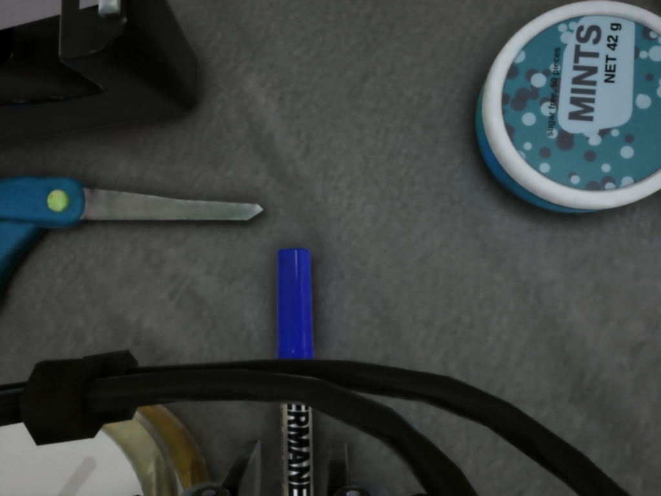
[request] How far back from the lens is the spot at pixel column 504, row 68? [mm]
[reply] 148
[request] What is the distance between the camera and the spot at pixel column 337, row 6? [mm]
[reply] 180
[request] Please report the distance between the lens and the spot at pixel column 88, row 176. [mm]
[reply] 188
